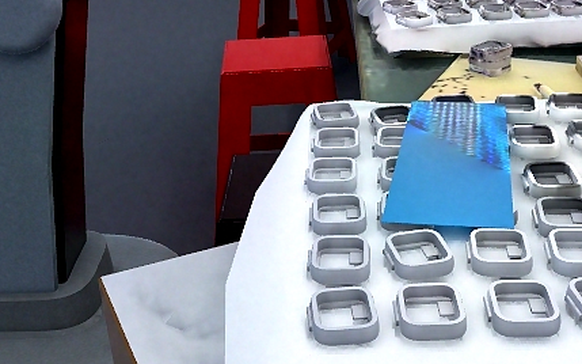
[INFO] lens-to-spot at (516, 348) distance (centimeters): 53.2
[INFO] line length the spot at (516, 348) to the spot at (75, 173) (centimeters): 109.8
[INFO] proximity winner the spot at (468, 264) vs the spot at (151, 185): spot at (468, 264)
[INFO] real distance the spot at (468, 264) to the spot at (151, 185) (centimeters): 205.1
